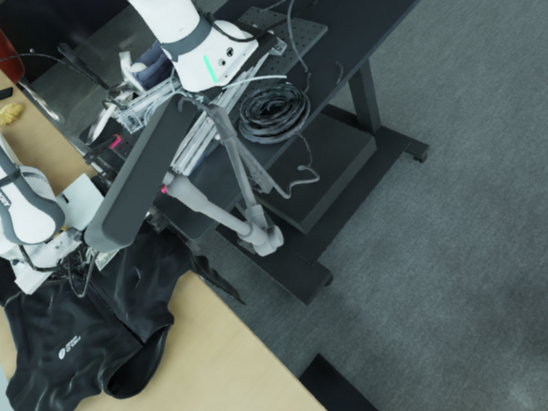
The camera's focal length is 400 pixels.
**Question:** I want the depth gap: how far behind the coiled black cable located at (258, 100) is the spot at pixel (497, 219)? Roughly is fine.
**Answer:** 52cm

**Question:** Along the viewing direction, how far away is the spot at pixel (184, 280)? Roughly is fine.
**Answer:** 97cm

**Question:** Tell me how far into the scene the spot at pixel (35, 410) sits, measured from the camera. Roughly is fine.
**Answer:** 90cm

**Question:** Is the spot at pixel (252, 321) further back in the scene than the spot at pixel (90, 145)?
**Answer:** yes

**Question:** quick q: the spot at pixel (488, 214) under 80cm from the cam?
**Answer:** no

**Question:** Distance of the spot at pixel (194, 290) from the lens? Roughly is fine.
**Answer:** 94cm

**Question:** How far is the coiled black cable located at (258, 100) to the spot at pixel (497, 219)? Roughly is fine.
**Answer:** 106cm

